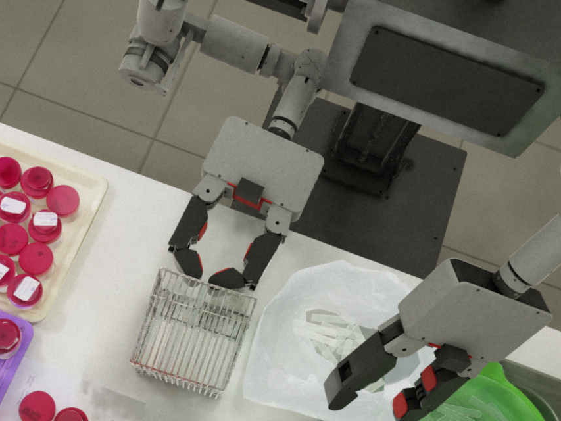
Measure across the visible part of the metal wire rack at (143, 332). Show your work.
Physical size ≈ 16.6 cm
Edge pixels: (175, 383), (208, 283)
Size in pixels = sqrt((208 - 175)^2 + (383 - 283)^2) = 105 px
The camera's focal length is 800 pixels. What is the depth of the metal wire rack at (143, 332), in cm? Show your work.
Distance from the camera = focal length * physical size / size in pixels = 800 * 16.6 / 105 = 126.5 cm
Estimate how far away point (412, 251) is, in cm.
193.3
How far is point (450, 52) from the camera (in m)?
1.021
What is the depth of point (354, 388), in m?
1.114
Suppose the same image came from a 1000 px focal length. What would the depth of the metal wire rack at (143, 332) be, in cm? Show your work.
Distance from the camera = focal length * physical size / size in pixels = 1000 * 16.6 / 105 = 158.1 cm
